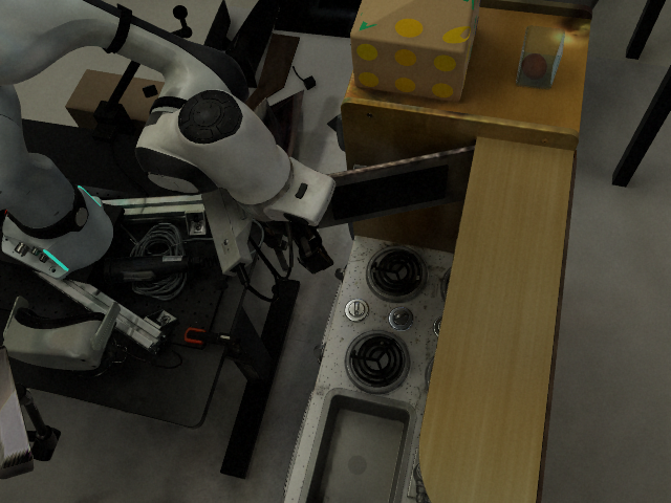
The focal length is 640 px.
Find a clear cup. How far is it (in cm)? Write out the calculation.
Position in the image: (540, 60)
Endpoints: (534, 87), (547, 27)
Span in the image = √((547 - 534)² + (87 - 27)²) = 61 px
Real span ≈ 9.4 cm
Depth = focal length × real span / span in the image = 640 × 9.4 / 61 = 98.6 cm
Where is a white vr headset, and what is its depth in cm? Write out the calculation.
Position in the image: (41, 348)
Endpoints: (4, 331), (109, 336)
Span in the image = √((109 - 4)² + (336 - 331)²) = 105 px
Real span ≈ 18.5 cm
Depth = focal length × real span / span in the image = 640 × 18.5 / 105 = 112.8 cm
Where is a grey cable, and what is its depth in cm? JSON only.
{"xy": [173, 239], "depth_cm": 129.6}
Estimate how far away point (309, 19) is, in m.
2.569
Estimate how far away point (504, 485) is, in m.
0.804
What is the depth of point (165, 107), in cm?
76.3
